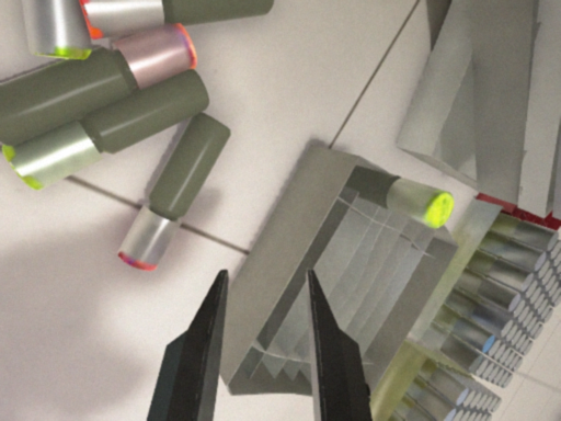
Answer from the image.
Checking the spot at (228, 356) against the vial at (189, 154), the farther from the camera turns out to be the spot at (228, 356).
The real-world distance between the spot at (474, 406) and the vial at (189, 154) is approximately 371 mm.
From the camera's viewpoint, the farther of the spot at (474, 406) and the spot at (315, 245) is the spot at (474, 406).
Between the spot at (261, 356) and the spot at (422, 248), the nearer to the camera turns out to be the spot at (261, 356).
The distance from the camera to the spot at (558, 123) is 195 mm.
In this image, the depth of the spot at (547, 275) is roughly 316 mm.
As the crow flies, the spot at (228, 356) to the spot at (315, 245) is 81 mm.
